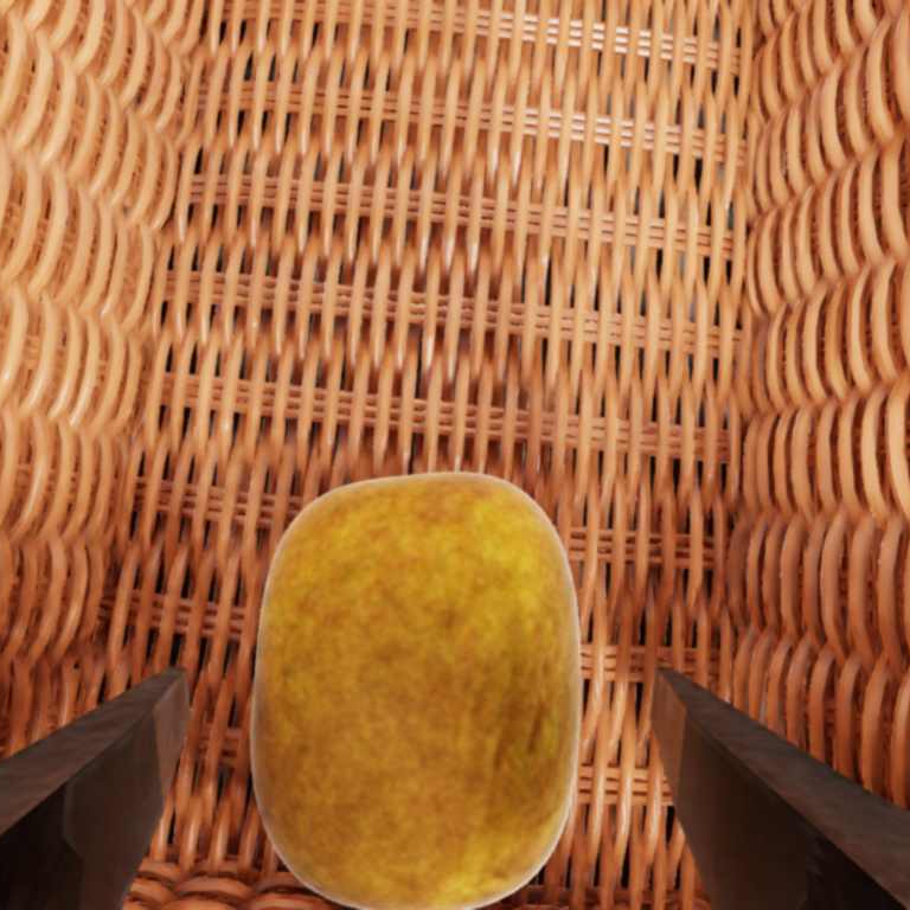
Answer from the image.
(1) Along the gripper's pointing direction, how far is the fingertip plane from pixel (619, 826)?
Solution: 0.8 cm
(2) how far to pixel (326, 279) from the fingertips
Solution: 8.9 cm
(3) Is pixel (50, 627) still farther away than 3 cm along the line the tool tip is pointing?
Solution: no
(4) What planar nudge makes the fingers point straight at pixel (619, 826)?
Solution: 3.6 cm to the right, then 3.3 cm down
(5) My fingers vs pixel (50, 627): how far apart, left to right?
Solution: 7.0 cm to the left
